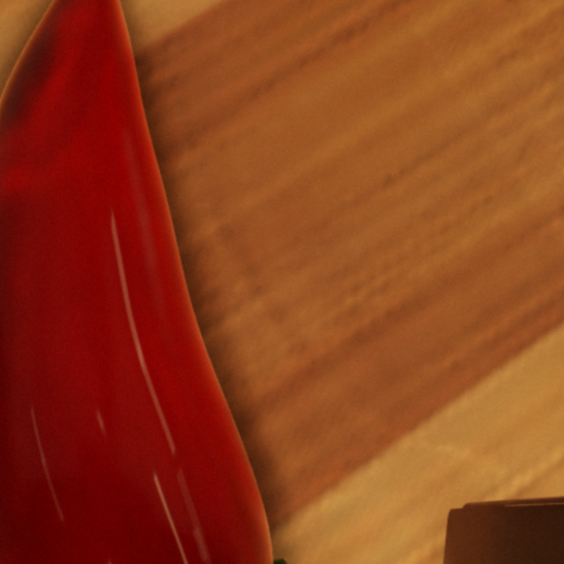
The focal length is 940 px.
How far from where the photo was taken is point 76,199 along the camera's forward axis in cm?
9.5

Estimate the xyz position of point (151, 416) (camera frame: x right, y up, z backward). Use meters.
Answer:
(-0.012, -0.012, -0.089)

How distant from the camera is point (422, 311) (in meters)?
0.117

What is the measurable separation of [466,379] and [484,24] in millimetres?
47

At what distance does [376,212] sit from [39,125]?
0.044m

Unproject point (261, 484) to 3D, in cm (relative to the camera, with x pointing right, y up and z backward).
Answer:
(-0.2, -2.4, -11.3)

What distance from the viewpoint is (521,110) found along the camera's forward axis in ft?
0.396

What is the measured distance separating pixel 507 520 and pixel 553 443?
5.6cm

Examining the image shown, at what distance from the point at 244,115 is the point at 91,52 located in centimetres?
2.3

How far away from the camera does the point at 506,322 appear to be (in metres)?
0.117

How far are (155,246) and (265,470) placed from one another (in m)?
0.032

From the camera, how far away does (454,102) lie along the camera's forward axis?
0.396 feet

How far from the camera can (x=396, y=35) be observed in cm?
12.2

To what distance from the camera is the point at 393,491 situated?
114 mm

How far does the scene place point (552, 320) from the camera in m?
0.117

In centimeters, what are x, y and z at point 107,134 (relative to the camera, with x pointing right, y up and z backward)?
(-1.9, 1.6, -10.0)

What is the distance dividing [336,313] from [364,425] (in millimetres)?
14

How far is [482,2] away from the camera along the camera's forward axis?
0.403 ft
